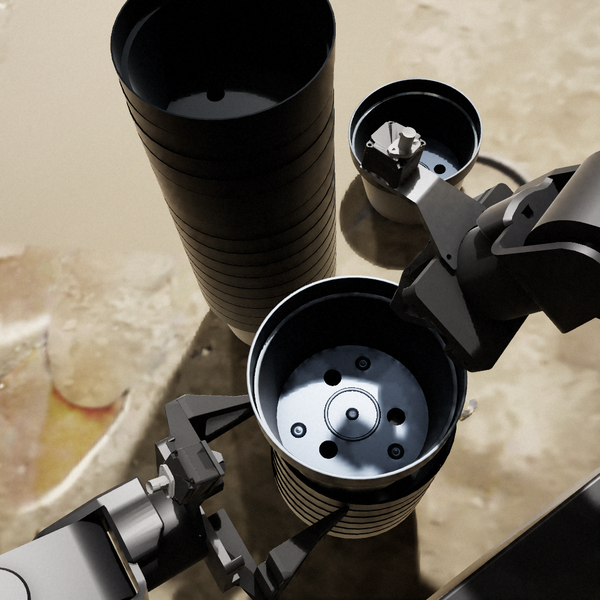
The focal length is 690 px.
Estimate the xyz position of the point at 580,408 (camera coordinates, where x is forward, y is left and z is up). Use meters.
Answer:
(0.702, -0.286, -0.111)

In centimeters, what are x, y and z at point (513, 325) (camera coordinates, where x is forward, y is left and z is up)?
(39.6, -12.3, -1.5)

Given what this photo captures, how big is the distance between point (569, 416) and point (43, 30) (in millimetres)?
892

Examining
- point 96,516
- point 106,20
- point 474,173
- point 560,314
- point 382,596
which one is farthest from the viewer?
point 106,20

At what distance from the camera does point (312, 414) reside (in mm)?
522

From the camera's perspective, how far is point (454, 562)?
65.8 centimetres

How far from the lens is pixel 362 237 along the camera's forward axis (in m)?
0.812

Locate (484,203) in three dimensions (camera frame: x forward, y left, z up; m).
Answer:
(0.406, -0.109, 0.057)

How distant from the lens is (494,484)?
0.682 metres

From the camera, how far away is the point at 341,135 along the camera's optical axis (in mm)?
875

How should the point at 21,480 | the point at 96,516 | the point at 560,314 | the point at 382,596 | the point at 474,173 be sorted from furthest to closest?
the point at 474,173
the point at 21,480
the point at 382,596
the point at 96,516
the point at 560,314

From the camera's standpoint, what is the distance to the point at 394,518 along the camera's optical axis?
0.547 metres

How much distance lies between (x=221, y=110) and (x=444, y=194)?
0.669 feet

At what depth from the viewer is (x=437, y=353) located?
48.3 centimetres

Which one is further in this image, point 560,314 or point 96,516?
point 96,516

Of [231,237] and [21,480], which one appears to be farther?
[21,480]

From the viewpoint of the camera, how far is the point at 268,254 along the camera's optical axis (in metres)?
0.544

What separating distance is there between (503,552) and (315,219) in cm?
27.5

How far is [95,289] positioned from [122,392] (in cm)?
13.9

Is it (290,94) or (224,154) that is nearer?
(224,154)

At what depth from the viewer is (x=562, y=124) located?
0.841 metres

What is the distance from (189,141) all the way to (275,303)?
22.5 cm

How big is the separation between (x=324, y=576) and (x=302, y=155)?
420 millimetres
